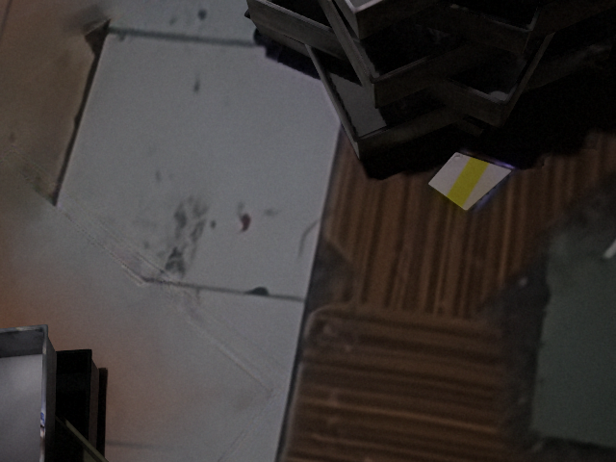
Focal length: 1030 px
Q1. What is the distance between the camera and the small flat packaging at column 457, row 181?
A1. 4.8 ft

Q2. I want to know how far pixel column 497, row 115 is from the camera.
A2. 4.3 ft

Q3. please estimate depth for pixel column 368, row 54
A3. 4.4 ft

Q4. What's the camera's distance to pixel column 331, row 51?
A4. 4.6 ft

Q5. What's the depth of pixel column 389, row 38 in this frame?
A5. 4.4 ft

